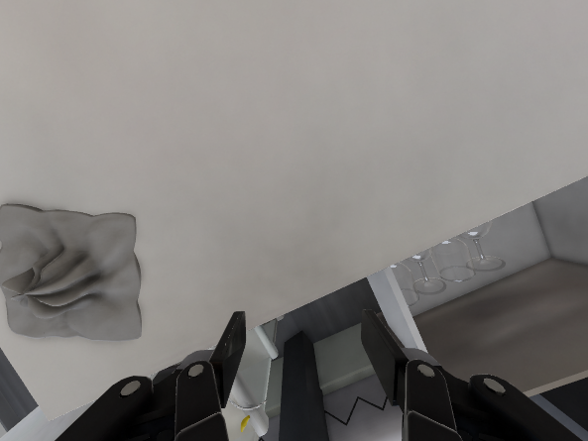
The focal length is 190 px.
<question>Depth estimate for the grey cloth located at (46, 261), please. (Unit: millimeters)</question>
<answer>about 169 mm</answer>
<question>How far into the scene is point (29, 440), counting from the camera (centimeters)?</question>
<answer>about 31.6 cm</answer>
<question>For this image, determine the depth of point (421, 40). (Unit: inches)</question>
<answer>about 6.8 in</answer>
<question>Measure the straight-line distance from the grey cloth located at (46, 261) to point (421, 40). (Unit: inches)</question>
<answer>about 15.5 in</answer>
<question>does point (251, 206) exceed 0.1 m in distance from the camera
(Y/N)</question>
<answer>Y</answer>
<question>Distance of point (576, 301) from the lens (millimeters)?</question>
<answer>about 294 mm</answer>
